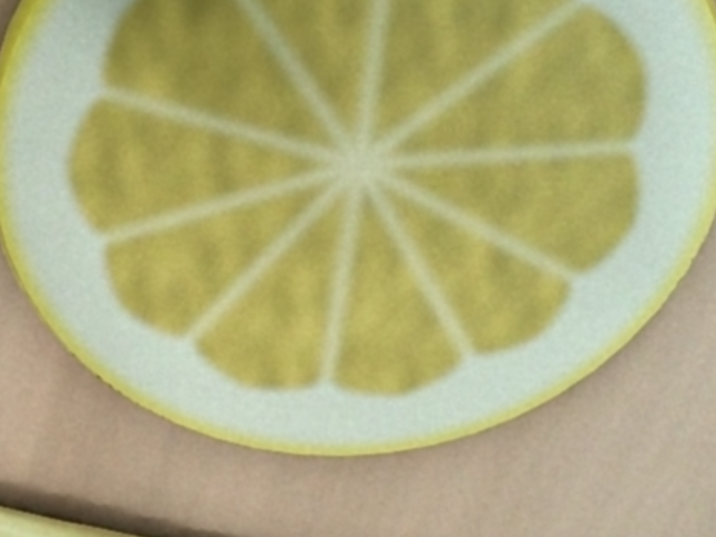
[request] Estimate the camera's range to the spot at pixel <627, 184>.
[reply] Around 18.1cm
[request] Please tell me the depth of the spot at pixel <394, 267> as seen from the camera.
[reply] Around 18.3cm
[request] depth from camera for the spot at pixel <5, 272>
[reply] Around 18.4cm
[request] How far off is the spot at pixel <77, 445> from the spot at pixel <627, 184>?
[reply] Around 5.3cm
[request] what is distance of the spot at pixel <77, 445> to the camera
[reply] Around 19.4cm
[request] From where this photo was taken, how far away is the spot at pixel <525, 114>?
[reply] Around 17.6cm
